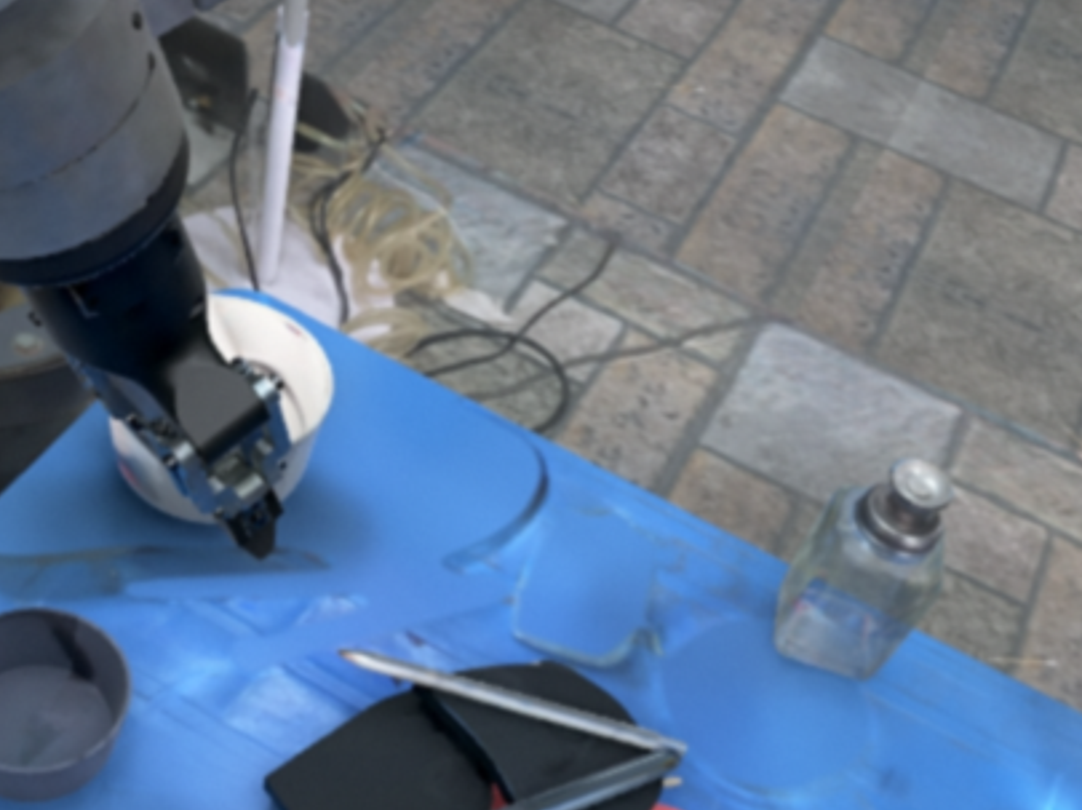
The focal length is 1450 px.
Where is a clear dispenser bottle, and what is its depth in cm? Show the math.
Location: (861, 602)
Edge pixels: (796, 556), (919, 620)
Apparent span = sqrt((919 - 796)^2 + (620 - 556)^2) = 139 px
True span ≈ 6.9 cm
Distance from the camera = focal length * true span / apparent span = 1450 * 6.9 / 139 = 72.0 cm
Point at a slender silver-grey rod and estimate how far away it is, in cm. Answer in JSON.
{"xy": [431, 677], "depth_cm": 63.8}
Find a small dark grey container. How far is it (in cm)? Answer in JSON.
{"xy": [68, 707], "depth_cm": 63.5}
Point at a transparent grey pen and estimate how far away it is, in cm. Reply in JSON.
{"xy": [610, 779], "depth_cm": 60.8}
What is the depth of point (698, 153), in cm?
180.2
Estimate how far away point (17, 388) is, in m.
0.895
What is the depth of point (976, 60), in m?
2.059
